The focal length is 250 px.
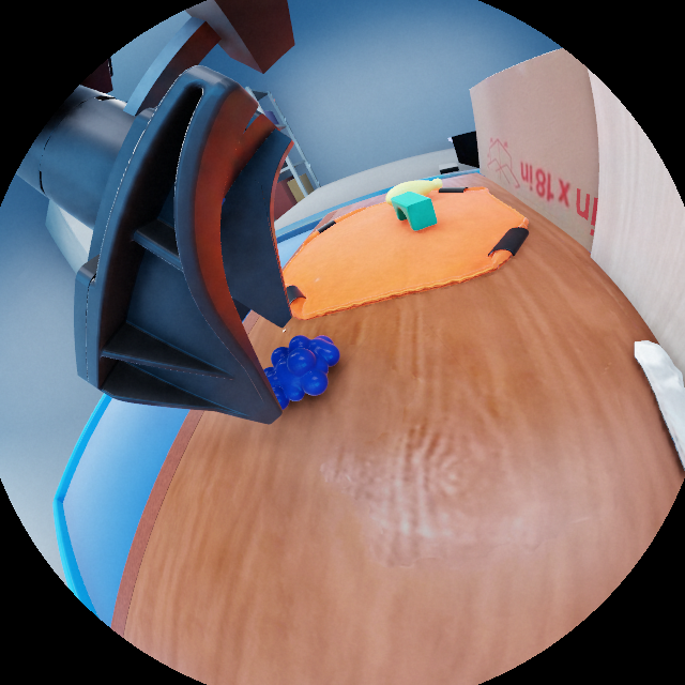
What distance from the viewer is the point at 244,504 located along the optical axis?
114mm

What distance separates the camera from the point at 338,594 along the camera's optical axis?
6.7 cm

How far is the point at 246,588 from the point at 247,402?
3.88 inches

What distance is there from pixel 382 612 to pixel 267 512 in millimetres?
76

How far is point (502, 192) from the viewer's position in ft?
0.876

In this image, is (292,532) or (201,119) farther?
(292,532)

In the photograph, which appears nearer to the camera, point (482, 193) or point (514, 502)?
point (514, 502)

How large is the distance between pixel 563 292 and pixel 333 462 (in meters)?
0.177

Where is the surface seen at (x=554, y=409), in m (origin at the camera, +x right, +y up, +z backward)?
(0.096, -0.030, -0.084)

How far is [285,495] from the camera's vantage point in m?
0.112

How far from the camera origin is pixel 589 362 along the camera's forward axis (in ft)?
0.284

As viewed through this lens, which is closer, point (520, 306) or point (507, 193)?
point (520, 306)

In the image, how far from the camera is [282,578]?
78mm

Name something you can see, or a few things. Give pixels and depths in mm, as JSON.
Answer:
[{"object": "blue toy grapes", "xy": [302, 376], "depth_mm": 144}, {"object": "orange cloth", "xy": [486, 237], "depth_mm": 195}]

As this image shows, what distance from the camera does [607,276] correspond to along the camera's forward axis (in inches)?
4.24

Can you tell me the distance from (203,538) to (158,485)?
0.079m

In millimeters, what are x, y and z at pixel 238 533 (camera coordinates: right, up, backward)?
(-56, -103, -102)

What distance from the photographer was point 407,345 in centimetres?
15.1
